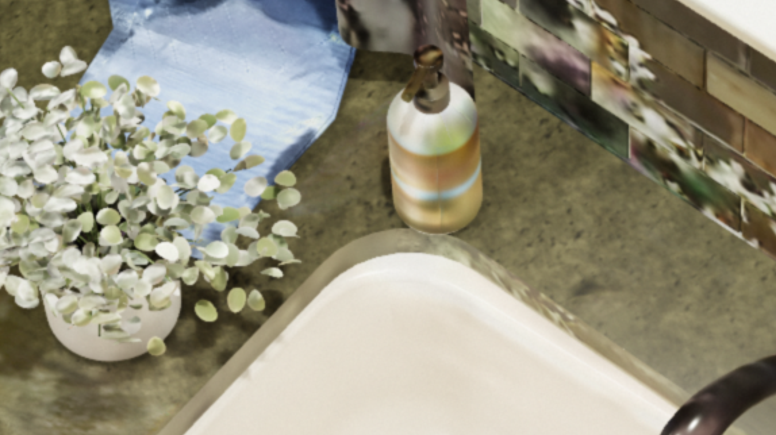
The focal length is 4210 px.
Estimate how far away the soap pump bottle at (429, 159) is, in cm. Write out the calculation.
Actual size ~ 6.1 cm
Endpoints: (390, 163), (479, 155)
Size in the image = sqrt((479 - 390)**2 + (163 - 155)**2) = 89 px
Distance from the camera = focal length * actual size / size in the image = 4210 * 6.1 / 89 = 288.6 cm
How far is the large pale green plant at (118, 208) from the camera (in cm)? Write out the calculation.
Actual size ~ 15.4 cm
Endpoints: (44, 308), (185, 120)
Size in the image = sqrt((185 - 44)**2 + (308 - 120)**2) = 235 px
Distance from the camera = focal length * actual size / size in the image = 4210 * 15.4 / 235 = 275.9 cm
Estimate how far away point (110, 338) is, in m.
2.778
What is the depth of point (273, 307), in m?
2.922
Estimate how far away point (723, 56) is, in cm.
278.0
